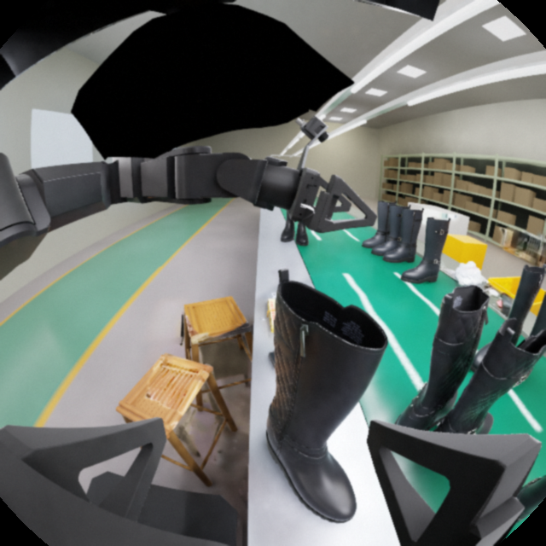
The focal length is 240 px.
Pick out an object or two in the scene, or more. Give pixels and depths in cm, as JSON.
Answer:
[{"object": "black boot", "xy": [309, 328], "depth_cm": 21.8}, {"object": "wooden stool", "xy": [166, 402], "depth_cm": 74.3}]

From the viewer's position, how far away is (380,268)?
125.3 centimetres

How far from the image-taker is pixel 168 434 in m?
0.625

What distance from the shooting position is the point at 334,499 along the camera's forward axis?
0.239 m

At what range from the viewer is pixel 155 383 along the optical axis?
32.25 inches

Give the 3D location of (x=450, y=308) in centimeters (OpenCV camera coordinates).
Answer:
(23.4, 4.7, 26.1)

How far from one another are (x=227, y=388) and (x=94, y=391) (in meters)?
0.942

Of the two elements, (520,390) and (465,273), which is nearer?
(520,390)

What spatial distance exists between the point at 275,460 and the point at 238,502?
802 millimetres

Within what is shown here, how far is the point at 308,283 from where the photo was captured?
3.376ft

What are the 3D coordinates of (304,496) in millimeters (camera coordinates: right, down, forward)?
(49, 342, 258)

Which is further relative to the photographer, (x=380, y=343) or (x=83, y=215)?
(x=83, y=215)

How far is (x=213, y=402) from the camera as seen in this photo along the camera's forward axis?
50.17 inches

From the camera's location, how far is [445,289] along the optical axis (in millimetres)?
1007

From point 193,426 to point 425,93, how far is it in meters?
1.984

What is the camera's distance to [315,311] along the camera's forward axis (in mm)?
287

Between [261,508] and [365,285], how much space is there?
96.9 centimetres

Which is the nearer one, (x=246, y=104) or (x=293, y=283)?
(x=246, y=104)
